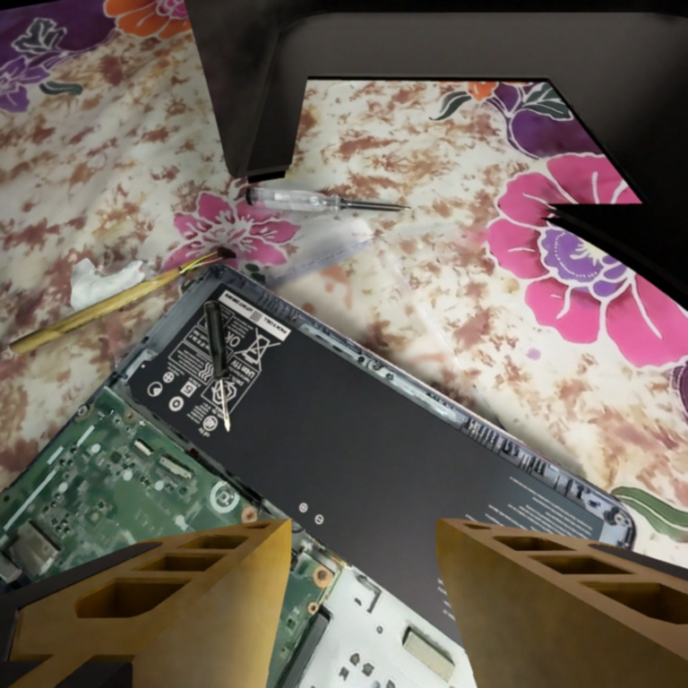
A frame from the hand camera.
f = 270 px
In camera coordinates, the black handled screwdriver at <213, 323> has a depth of 16.0 centimetres.
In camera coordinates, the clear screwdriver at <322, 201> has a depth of 21.5 centimetres.
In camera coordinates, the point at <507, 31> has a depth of 2.4 centimetres.
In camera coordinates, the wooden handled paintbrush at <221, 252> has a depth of 21.3 centimetres.
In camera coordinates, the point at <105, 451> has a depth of 14.9 centimetres.
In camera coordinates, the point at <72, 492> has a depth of 14.4 centimetres.
